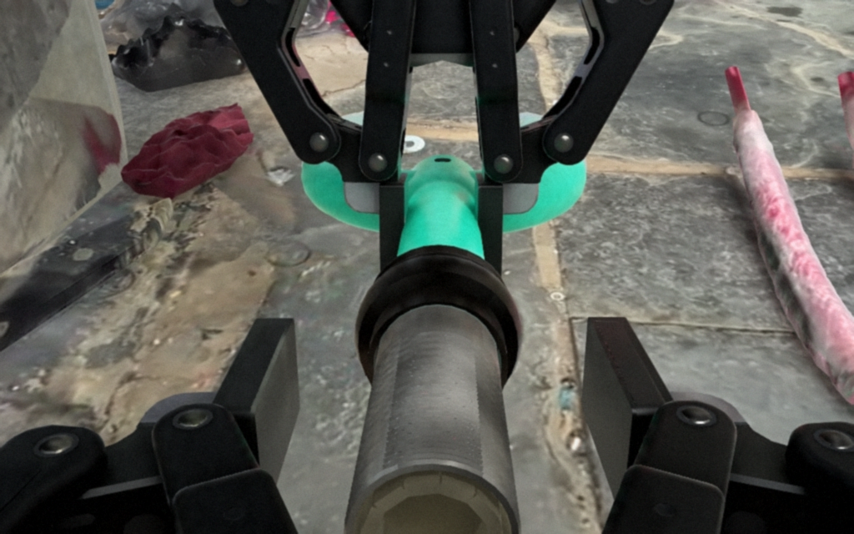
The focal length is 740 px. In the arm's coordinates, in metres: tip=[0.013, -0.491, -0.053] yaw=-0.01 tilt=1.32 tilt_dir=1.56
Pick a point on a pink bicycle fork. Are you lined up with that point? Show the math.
Pink bicycle fork: at (829, 325)
Spot straight below the gripper: (439, 388)
Gap right in the picture ≈ 0.219 m
Gap up in the picture ≈ 0.191 m
Picture right, in the arm's axes = (cos(yaw), sin(yaw)) = (cos(-0.01), sin(-0.01)) = (1.000, -0.010)
Picture up, in the arm's axes = (-sin(yaw), cos(yaw)) = (0.010, 1.000)
Move = gap right × picture right + gap up × picture up = 0.219 × (1.000, -0.010) + 0.191 × (0.010, 1.000) = (0.221, 0.189) m
Goal = tip + move = (0.013, -0.491) + (0.221, 0.189) = (0.234, -0.302) m
Length of the move = √(0.221² + 0.189²) = 0.291 m
Lined up (within 0.02 m)? 0.291 ≥ 0.02, so no
